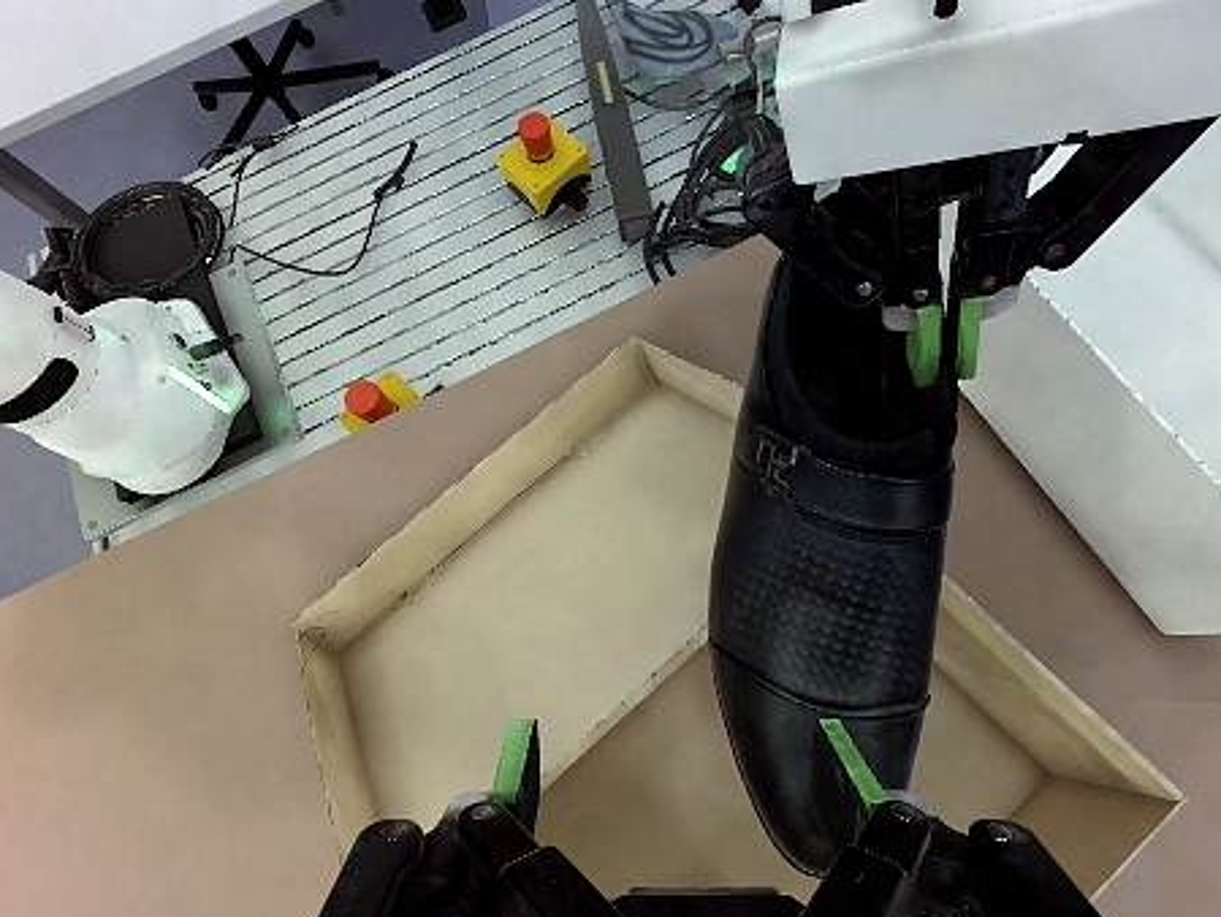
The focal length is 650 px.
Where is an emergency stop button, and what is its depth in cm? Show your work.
Location: (535, 161)
Edges: (513, 141), (587, 203)
Size in pixels = √((587 − 513)² + (203 − 141)²) = 97 px
Actual size ≈ 10.2 cm
Depth = focal length × actual size ÷ size in pixels = 650 × 10.2 ÷ 97 = 68.4 cm
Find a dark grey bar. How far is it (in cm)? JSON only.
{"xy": [633, 188], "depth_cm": 67.8}
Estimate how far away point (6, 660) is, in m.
0.527
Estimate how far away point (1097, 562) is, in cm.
44.5
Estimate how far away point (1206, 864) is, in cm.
38.9
